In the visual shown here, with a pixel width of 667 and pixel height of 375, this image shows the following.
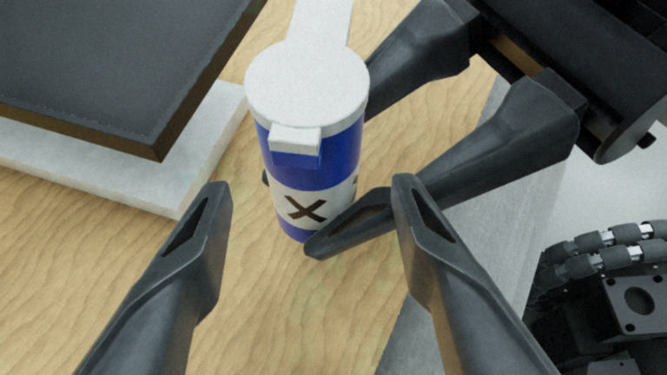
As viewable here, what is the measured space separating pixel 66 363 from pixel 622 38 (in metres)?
0.20

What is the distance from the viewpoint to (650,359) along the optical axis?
0.41 meters

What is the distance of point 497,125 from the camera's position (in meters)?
0.11

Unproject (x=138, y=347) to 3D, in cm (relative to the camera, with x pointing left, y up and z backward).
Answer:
(2.8, -2.3, -6.2)

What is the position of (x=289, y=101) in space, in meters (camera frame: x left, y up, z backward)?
(0.009, 0.018, -0.088)

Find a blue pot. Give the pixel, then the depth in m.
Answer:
(313, 78), 0.092 m

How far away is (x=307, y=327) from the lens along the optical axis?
16.5cm

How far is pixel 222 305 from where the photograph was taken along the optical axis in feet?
0.55

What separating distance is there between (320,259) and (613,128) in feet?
0.28

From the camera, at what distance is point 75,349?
6.28 inches

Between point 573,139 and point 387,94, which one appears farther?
point 387,94

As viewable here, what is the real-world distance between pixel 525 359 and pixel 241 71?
0.21 m

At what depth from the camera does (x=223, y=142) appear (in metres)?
0.20

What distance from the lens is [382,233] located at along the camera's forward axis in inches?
4.91

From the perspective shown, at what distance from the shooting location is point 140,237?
0.18 metres

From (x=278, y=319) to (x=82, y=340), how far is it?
73mm

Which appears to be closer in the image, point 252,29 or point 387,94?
point 387,94

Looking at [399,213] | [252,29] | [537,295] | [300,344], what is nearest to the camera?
[399,213]
